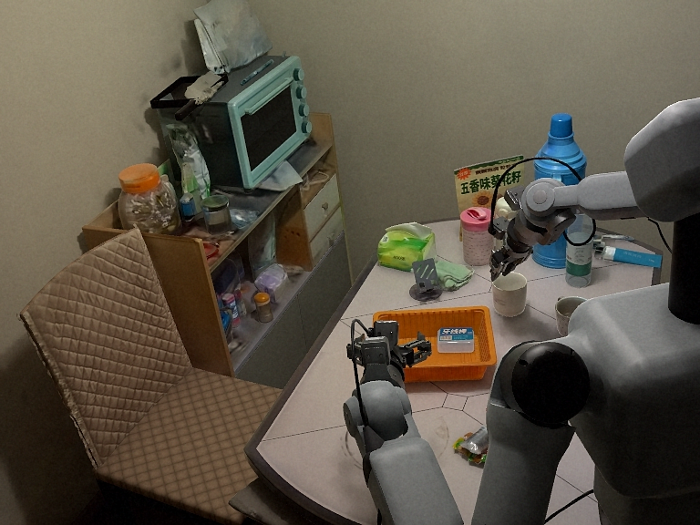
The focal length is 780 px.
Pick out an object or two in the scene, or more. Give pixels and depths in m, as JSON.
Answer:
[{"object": "blue squeeze tube", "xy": [644, 260], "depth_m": 1.936}, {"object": "grey phone stand", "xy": [421, 293], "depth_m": 1.931}, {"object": "green tissue pack", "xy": [400, 242], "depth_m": 2.007}, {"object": "box", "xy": [464, 337], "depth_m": 1.721}]

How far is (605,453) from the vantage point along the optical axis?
3.298 feet

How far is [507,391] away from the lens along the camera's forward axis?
3.271 feet

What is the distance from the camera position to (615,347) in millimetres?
961

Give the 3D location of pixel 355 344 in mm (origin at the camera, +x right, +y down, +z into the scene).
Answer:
(11, 146, 1389)

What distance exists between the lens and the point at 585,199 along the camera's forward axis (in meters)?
1.42

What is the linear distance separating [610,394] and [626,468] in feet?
0.35

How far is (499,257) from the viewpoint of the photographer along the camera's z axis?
1643mm

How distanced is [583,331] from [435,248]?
105.7 cm

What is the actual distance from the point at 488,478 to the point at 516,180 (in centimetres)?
118.3

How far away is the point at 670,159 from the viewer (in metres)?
0.86

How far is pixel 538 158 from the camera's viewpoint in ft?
4.93

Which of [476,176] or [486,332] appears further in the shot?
[476,176]

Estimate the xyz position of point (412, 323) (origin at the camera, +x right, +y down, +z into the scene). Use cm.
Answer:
(14.2, 13.8, 177.9)

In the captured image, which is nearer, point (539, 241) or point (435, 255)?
point (539, 241)

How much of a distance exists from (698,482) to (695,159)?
434 mm

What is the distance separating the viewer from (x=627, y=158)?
95.1 cm

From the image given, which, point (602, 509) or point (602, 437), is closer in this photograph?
point (602, 437)
